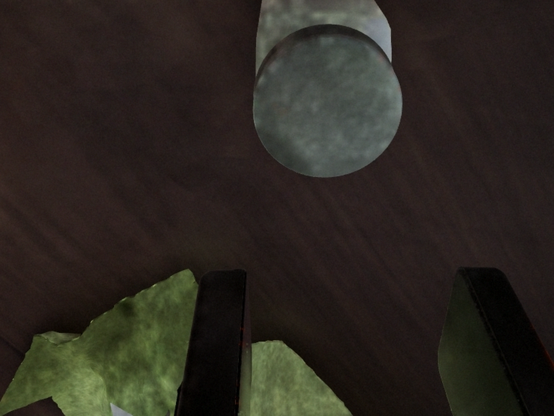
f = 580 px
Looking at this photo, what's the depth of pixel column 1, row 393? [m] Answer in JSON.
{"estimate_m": 0.376}
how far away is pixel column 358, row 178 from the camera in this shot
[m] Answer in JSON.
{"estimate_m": 0.292}
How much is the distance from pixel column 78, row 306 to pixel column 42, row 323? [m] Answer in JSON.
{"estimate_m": 0.027}
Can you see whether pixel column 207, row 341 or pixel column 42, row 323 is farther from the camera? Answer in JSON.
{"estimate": "pixel column 42, row 323"}
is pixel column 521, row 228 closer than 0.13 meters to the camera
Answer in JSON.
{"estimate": false}
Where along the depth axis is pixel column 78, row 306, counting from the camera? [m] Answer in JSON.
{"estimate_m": 0.337}
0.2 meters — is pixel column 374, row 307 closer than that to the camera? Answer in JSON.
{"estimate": false}
